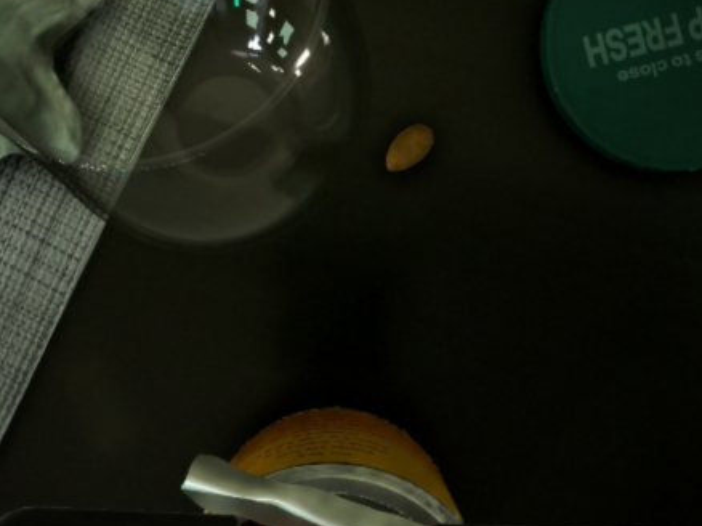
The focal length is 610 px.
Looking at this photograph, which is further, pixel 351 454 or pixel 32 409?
pixel 32 409

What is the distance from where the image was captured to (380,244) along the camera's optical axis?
213 mm

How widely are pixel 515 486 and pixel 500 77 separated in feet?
0.467

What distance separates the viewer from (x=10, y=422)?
210 mm

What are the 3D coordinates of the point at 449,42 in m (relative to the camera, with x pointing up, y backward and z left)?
(0.076, -0.213, -0.034)

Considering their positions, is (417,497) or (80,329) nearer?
(417,497)

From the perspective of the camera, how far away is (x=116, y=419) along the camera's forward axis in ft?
0.691

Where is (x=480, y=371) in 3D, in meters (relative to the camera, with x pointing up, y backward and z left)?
(-0.038, -0.214, -0.045)

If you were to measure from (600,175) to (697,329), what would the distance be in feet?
0.208

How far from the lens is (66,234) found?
0.685ft

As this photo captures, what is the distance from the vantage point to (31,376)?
0.683ft

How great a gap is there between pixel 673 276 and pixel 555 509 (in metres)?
0.091

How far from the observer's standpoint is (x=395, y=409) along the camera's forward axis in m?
0.213

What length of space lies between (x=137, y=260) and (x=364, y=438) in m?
0.100

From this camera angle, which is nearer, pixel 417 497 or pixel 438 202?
pixel 417 497

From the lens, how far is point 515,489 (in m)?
0.214

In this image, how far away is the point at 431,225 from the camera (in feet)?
0.699
